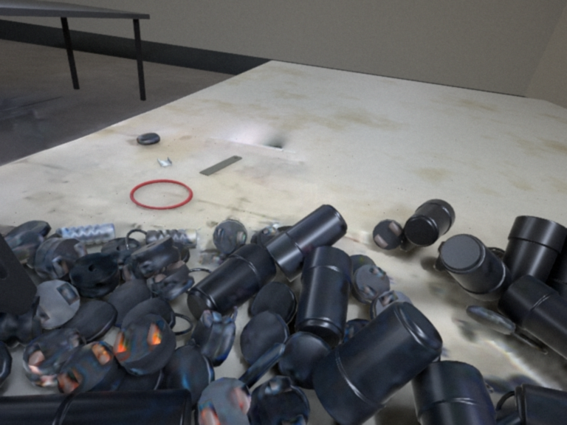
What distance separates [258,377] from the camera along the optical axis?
129 millimetres

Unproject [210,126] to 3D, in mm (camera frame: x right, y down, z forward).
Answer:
(-94, -111, 437)

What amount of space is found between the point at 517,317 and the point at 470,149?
0.38 meters

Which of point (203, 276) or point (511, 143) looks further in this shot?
point (511, 143)

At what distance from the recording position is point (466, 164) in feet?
1.39

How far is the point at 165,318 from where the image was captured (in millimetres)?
147

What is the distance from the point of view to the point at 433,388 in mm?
115

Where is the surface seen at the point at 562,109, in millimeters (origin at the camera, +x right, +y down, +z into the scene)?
(755, -278, 916)

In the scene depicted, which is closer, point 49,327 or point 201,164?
point 49,327

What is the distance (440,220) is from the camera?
215mm

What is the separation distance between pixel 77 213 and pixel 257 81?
602 millimetres

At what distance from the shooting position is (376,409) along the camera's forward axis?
0.12 meters

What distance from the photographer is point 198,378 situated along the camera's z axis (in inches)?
4.98

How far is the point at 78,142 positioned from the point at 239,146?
16.2 centimetres

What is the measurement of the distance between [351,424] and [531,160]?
1.636ft

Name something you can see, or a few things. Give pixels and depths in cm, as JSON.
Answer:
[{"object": "loose fitting", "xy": [232, 229], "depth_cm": 20.6}, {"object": "loose housing", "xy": [312, 228], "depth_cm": 18.2}, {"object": "black cylinder", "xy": [464, 396], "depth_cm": 11.0}]

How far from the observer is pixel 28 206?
0.23 meters

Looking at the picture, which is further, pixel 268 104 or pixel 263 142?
pixel 268 104
